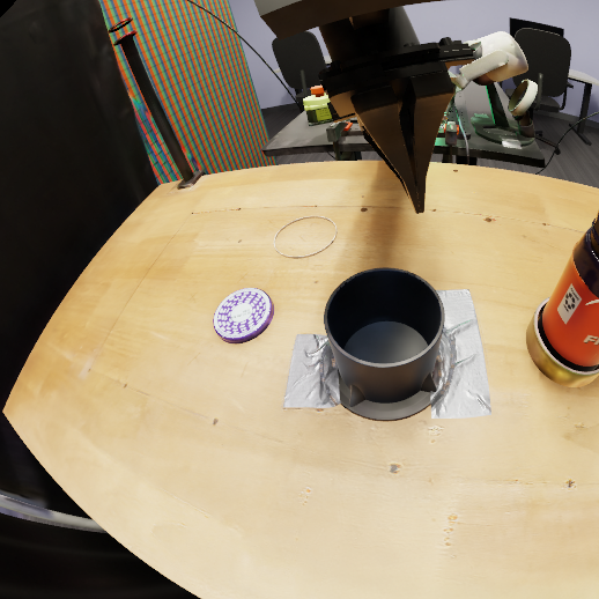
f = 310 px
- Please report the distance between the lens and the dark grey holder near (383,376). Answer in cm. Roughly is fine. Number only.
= 18
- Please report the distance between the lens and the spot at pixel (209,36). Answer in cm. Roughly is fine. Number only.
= 98
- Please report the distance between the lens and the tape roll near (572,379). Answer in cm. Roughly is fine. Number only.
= 17
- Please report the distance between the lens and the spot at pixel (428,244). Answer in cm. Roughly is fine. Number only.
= 32
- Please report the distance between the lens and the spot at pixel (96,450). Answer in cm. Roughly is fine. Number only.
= 26
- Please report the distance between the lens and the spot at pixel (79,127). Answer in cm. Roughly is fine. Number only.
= 47
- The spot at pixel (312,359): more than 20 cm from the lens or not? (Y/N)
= Y
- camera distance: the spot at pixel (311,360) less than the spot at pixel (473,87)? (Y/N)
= Y
